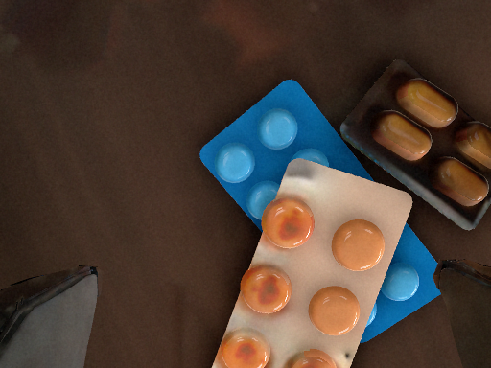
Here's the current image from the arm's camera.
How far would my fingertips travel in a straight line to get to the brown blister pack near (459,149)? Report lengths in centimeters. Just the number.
10.2

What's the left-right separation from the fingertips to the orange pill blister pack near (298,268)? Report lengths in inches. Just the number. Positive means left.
-0.5

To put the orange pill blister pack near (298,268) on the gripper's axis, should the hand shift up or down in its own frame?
down

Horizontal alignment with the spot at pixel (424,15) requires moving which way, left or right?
right

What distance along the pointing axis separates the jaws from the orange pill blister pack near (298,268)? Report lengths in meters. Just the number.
0.066

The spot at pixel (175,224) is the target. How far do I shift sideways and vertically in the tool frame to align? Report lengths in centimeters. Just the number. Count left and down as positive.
+2.9, +3.2

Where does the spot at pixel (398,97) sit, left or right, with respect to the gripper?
right

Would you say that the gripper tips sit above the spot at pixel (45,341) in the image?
yes

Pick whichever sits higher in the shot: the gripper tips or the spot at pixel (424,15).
the spot at pixel (424,15)

